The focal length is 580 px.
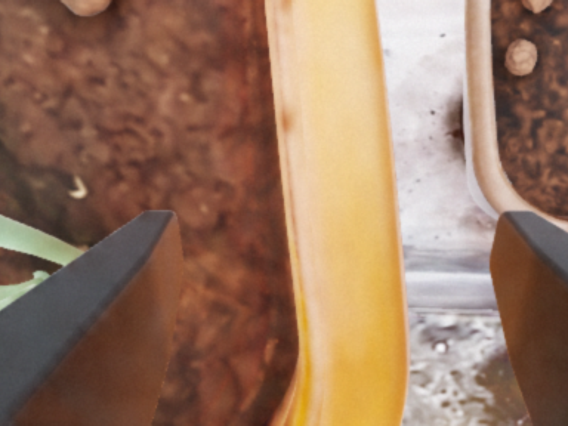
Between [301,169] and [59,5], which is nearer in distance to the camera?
[301,169]

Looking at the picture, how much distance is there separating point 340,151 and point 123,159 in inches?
2.64

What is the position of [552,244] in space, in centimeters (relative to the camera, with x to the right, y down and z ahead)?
(3.2, 0.4, 6.9)

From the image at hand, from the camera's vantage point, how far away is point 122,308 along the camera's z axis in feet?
0.205

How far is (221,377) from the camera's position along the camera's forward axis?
153 millimetres

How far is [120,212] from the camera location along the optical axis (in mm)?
152

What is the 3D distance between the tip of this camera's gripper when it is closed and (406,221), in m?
0.436

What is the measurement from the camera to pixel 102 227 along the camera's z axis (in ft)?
0.502

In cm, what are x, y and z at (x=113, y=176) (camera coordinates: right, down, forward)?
(-4.3, -0.9, 14.7)

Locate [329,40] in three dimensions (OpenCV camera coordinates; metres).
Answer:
(0.008, -0.030, 0.103)

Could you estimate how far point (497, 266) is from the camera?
0.268 feet

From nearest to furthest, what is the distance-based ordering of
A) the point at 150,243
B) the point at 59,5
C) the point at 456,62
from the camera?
the point at 150,243 < the point at 59,5 < the point at 456,62

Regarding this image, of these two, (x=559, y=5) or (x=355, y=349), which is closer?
(x=355, y=349)

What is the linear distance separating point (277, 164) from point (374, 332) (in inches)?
2.09

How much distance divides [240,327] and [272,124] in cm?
5.3

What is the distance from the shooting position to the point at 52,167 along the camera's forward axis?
0.490 ft

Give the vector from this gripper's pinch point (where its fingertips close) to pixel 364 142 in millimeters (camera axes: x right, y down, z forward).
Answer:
(7, -17, 19)

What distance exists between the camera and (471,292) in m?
0.388

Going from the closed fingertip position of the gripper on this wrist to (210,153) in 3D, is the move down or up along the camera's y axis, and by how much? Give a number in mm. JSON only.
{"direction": "up", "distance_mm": 19}

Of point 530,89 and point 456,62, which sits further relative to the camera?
point 456,62

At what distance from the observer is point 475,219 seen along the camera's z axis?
0.499 m

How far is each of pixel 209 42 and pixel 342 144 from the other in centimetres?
5.0

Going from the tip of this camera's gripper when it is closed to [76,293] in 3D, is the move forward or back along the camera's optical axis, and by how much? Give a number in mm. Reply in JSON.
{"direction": "back", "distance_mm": 25}

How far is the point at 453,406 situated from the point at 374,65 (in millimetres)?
257

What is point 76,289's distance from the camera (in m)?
0.061

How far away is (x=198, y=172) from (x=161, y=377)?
79 mm

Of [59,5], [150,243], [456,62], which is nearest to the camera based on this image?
[150,243]
